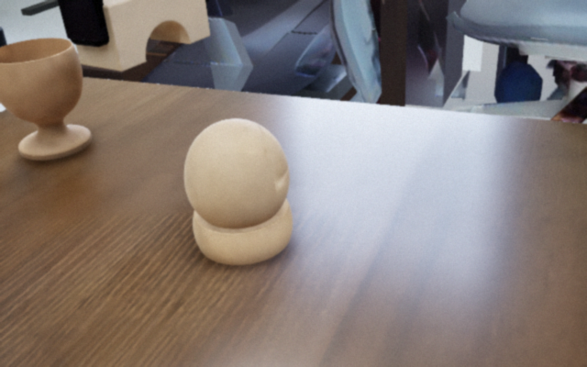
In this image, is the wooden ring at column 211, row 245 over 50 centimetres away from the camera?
No
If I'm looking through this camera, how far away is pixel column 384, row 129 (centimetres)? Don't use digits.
Thirty-six centimetres
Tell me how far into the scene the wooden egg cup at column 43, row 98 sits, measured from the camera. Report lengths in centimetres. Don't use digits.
Thirty-three centimetres
